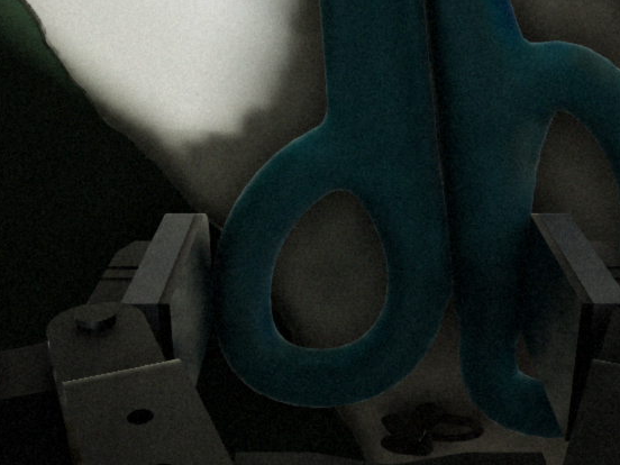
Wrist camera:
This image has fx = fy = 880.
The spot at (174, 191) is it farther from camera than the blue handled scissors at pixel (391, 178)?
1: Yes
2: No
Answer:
1
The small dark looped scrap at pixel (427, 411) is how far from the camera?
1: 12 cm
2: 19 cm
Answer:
2
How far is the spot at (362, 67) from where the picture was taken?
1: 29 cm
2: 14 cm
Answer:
2
